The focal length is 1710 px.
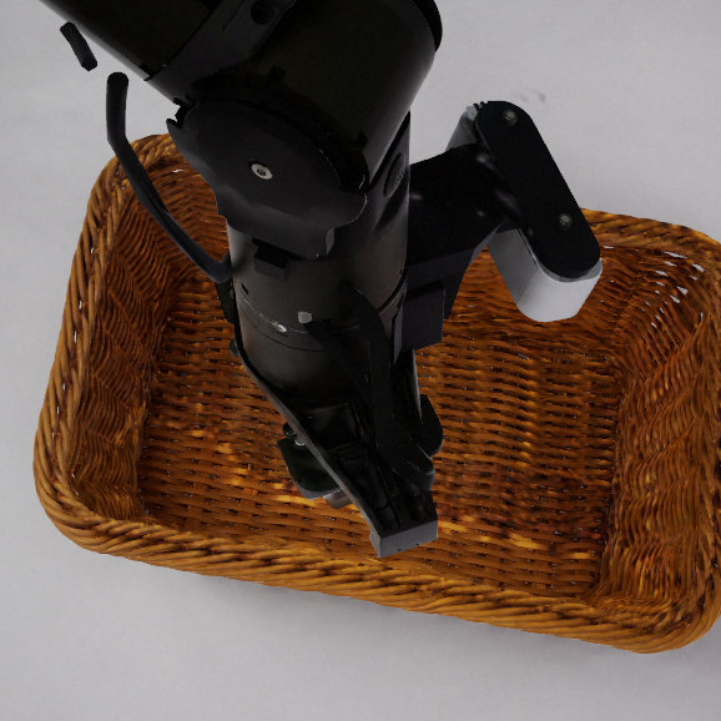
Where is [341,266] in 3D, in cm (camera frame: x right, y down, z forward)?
(-0.6, -2.8, 50.6)

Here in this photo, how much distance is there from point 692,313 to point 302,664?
23.6 cm

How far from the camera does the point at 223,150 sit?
17.96 inches

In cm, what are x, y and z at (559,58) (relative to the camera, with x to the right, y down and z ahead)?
(10.5, -16.0, 90.2)

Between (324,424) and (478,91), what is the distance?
1.167 ft

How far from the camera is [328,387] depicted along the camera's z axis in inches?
22.69

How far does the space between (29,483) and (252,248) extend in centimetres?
31.5

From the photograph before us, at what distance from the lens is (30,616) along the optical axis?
764 mm

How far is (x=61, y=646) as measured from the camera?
760 mm

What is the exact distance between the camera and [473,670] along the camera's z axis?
0.778 metres

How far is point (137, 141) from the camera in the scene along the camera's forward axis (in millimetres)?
749

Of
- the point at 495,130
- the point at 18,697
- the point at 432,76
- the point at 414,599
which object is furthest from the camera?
the point at 432,76

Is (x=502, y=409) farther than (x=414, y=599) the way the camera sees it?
Yes

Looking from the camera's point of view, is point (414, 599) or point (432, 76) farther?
point (432, 76)

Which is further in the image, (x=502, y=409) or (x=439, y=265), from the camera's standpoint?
(x=502, y=409)

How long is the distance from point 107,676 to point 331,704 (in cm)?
10.0

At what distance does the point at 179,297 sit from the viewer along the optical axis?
80.5 cm

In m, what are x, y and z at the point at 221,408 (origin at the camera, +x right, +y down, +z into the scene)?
(-0.064, 0.022, 0.788)

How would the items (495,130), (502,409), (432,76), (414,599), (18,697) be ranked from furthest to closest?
1. (432,76)
2. (502,409)
3. (18,697)
4. (414,599)
5. (495,130)

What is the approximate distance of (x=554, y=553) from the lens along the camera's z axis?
2.564ft

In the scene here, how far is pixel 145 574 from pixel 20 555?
0.186 feet

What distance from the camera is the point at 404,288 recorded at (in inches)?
21.88

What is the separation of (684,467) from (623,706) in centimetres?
11.8
